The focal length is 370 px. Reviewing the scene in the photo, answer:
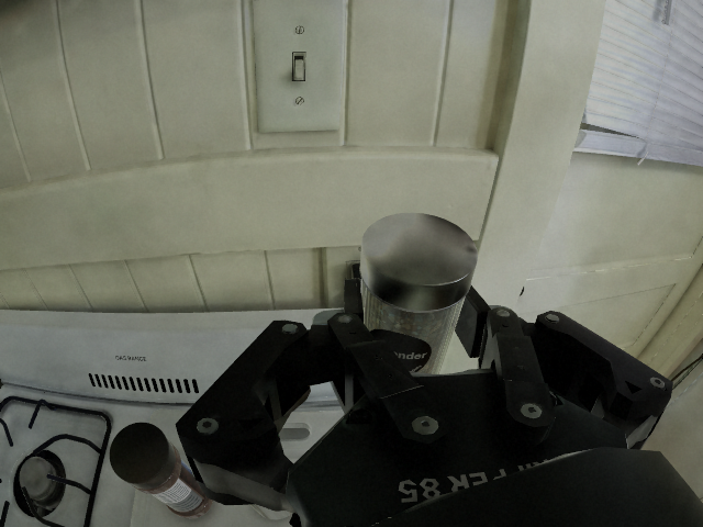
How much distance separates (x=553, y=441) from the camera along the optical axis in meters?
0.068

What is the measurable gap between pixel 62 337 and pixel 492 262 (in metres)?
0.540

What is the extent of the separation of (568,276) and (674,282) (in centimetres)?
50.4

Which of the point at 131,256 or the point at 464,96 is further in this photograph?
the point at 131,256

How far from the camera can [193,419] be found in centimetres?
7.4

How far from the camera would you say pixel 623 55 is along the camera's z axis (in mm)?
352

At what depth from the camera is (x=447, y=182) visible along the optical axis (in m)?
0.332

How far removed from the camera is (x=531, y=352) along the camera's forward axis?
9.3 cm

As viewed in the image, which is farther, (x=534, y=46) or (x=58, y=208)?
(x=58, y=208)

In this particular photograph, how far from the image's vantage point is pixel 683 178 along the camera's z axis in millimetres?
534

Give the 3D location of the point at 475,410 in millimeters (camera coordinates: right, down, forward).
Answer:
(31, 36, 82)

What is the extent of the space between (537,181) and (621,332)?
34.00 inches

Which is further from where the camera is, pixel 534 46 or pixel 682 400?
pixel 682 400

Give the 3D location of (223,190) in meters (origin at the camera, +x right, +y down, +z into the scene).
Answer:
(-0.114, -0.065, 0.307)

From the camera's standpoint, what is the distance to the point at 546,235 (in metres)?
0.580

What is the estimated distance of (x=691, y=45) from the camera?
32.9cm

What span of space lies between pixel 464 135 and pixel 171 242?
302 mm
